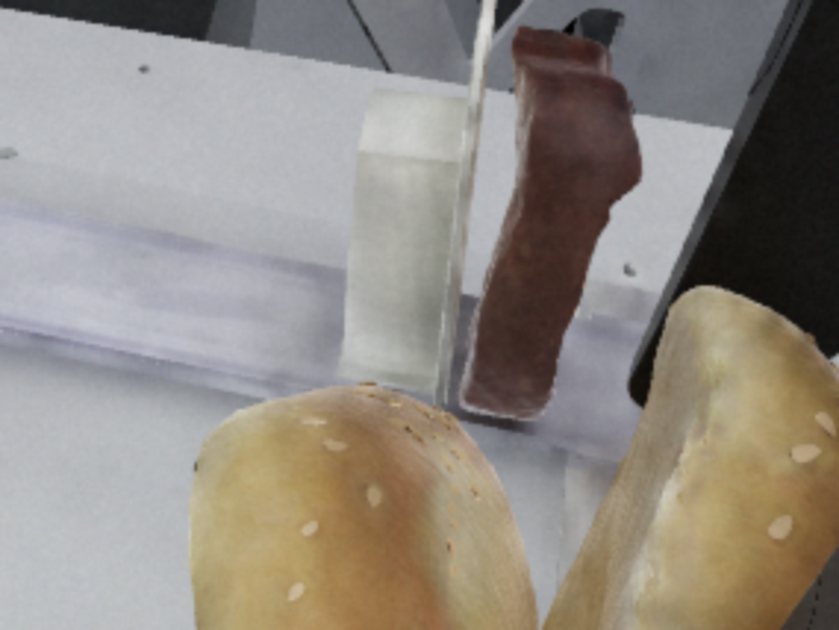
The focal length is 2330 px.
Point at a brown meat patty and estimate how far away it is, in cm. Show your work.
Pixel: (572, 131)
Opposite edges: (529, 420), (588, 38)
Span in pixels = √((588 − 529)² + (420 − 38)²) = 387 px
True span ≈ 5.9 cm
Distance from the camera = focal length × true span ÷ span in pixels = 2330 × 5.9 ÷ 387 = 35.5 cm
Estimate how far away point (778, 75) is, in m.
0.25
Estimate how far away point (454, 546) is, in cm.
23.9
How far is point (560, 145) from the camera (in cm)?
33.1
